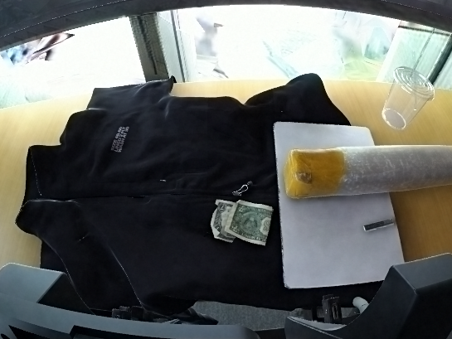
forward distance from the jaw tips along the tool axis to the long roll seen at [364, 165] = 25.6 centimetres.
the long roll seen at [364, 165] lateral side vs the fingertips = Right.
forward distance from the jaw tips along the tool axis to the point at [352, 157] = 26.7 centimetres.
